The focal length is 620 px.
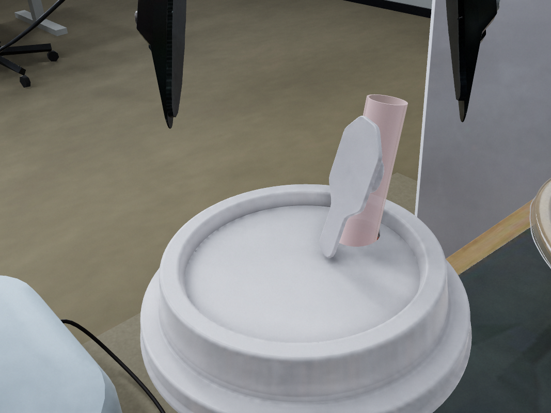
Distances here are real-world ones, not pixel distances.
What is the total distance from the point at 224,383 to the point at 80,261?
1692mm

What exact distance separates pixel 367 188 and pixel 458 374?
51mm

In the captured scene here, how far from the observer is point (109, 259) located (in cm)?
174.5

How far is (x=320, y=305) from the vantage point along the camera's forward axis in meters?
0.16

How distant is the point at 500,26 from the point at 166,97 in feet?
3.19

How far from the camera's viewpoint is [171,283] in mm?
161

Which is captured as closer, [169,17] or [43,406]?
[169,17]

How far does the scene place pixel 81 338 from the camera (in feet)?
4.86

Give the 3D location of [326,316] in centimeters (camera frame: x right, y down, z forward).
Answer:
(1.2, 2.7, 15.4)

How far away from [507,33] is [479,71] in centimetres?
7.5

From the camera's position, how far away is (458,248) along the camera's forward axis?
4.288 feet

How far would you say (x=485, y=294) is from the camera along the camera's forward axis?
43.9 centimetres

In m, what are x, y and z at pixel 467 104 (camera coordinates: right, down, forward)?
(0.064, -0.034, 0.211)

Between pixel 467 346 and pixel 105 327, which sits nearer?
pixel 467 346

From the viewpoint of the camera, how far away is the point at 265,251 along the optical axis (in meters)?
0.18

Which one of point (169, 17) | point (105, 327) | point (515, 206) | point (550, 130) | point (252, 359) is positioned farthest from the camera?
point (105, 327)

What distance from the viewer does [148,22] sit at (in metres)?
0.22
